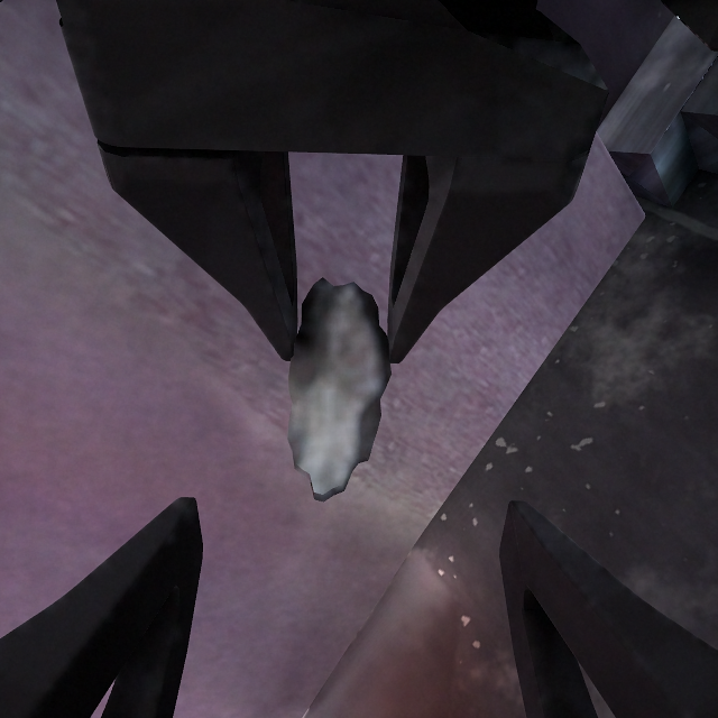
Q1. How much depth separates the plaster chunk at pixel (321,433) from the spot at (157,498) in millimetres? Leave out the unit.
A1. 148

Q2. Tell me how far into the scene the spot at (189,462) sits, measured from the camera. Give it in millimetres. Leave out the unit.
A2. 293

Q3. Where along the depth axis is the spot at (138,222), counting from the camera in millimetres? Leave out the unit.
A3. 234

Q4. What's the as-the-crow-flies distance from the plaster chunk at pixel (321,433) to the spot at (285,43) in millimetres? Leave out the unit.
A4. 90

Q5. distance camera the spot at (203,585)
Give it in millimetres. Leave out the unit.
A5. 325

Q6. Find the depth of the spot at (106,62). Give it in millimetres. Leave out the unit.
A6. 73

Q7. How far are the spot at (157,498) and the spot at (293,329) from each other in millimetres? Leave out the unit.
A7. 181

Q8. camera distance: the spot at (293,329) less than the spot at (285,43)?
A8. No.

